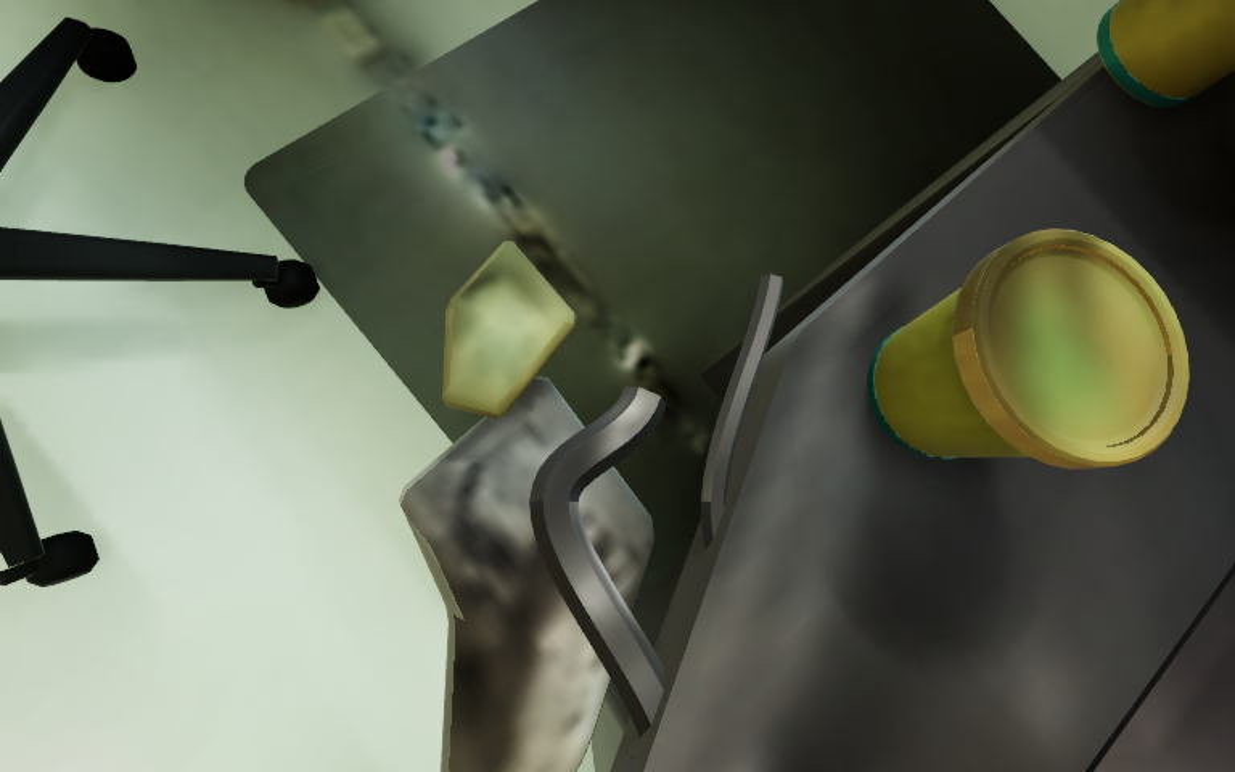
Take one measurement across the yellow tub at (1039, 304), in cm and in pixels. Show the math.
Real size: about 5.5 cm
Edge pixels: (1021, 456), (1039, 230)
Size in the image = sqrt((1039 - 1021)^2 + (456 - 230)^2) = 227 px
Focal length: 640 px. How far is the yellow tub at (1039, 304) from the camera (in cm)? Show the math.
Depth = focal length * real size / size in the image = 640 * 5.5 / 227 = 15.5 cm
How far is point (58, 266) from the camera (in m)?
0.607
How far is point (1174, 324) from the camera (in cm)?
15.7
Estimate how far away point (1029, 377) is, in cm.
15.0
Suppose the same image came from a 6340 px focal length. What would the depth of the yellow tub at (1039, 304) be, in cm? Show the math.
Depth = focal length * real size / size in the image = 6340 * 5.5 / 227 = 153.6 cm
